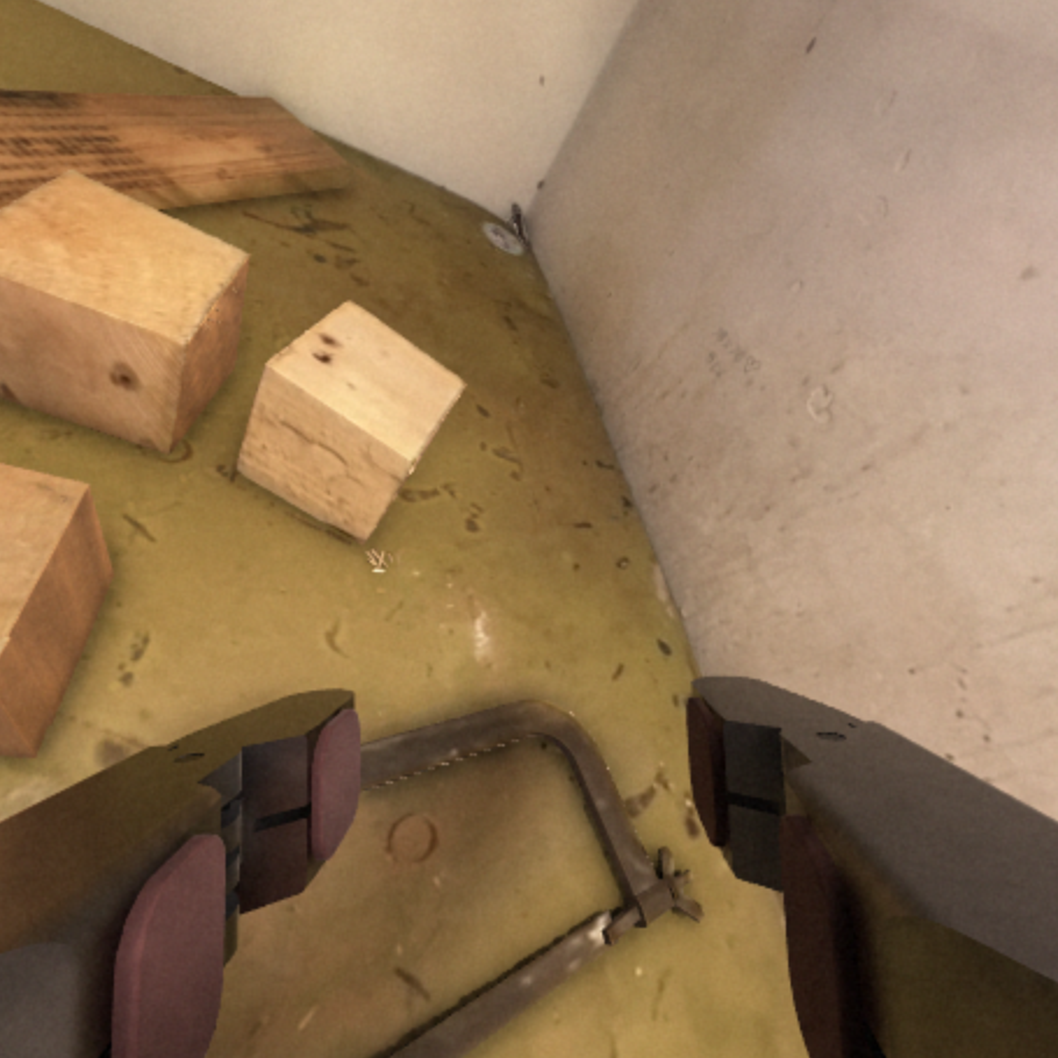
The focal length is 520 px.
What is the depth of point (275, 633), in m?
0.247
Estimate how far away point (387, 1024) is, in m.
0.195
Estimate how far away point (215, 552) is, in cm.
25.2
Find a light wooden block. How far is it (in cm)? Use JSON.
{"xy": [349, 440], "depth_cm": 24.5}
